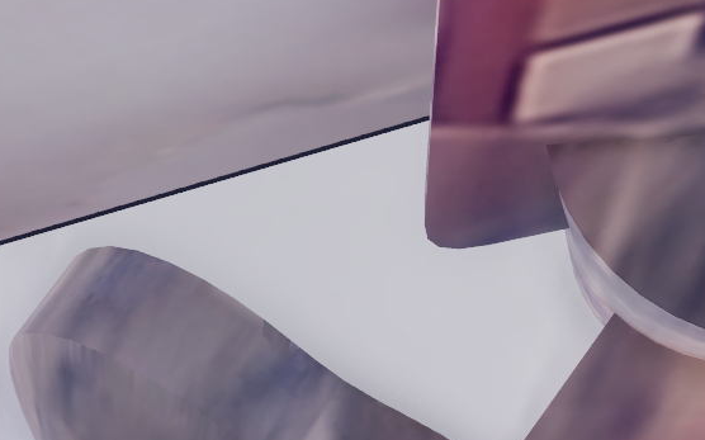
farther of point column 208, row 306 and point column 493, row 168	point column 208, row 306
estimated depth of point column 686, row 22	0.262 m
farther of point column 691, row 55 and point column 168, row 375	point column 168, row 375
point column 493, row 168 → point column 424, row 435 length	0.099 m
